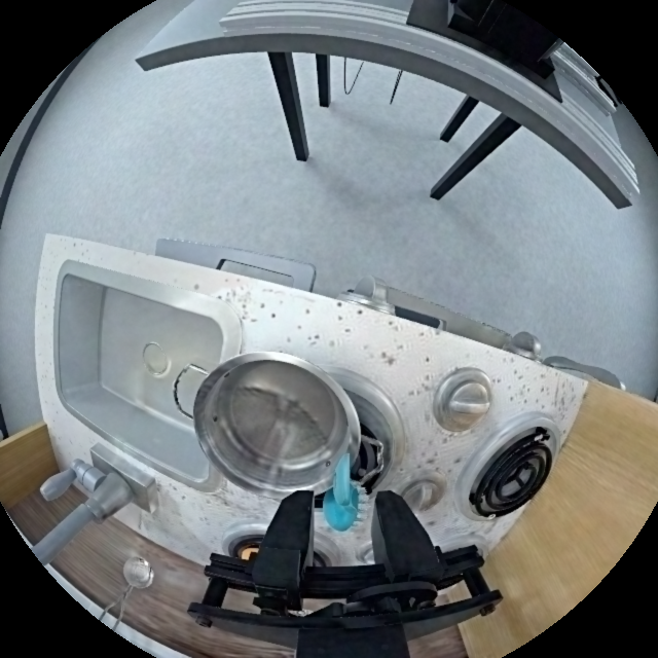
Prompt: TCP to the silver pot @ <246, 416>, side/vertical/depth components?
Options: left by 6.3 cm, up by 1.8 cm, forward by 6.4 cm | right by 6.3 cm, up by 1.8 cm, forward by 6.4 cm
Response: left by 6.3 cm, up by 1.8 cm, forward by 6.4 cm

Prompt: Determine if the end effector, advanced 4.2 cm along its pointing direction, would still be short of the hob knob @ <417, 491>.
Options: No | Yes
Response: Yes

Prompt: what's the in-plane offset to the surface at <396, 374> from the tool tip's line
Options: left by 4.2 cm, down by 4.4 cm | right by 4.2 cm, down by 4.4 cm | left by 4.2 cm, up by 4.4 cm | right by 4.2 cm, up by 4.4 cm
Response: right by 4.2 cm, up by 4.4 cm

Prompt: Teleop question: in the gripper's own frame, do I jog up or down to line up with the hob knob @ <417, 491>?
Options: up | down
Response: down

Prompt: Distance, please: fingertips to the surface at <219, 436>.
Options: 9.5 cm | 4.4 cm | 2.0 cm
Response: 9.5 cm

